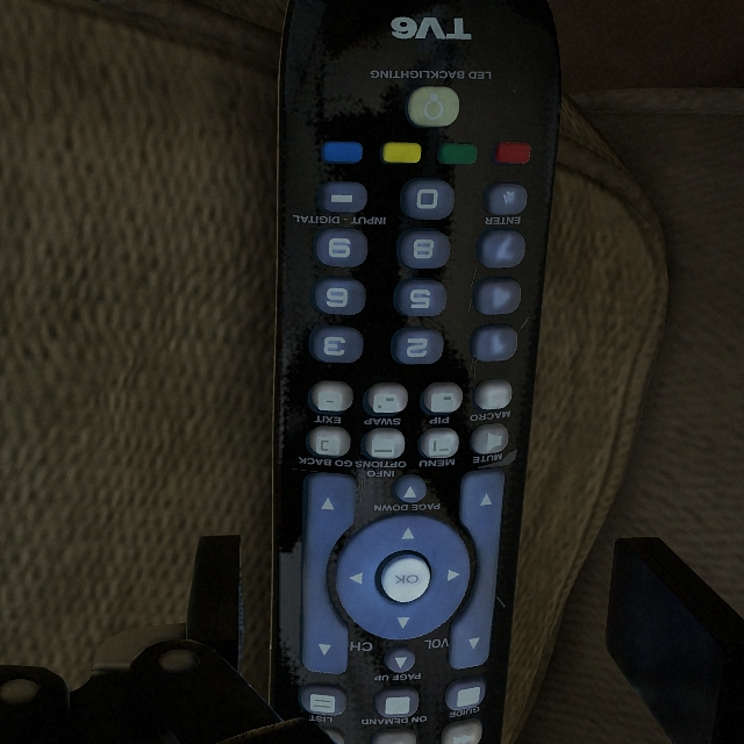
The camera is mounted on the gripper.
In the gripper's frame, the spot at pixel (455, 287) sits relative to its pointing line, up or down, at five centimetres up.
Counting only the direction the gripper points, the spot at pixel (273, 530) is ahead of the jaw tips by one centimetre.
The spot at pixel (455, 287) sits sixteen centimetres from the camera.
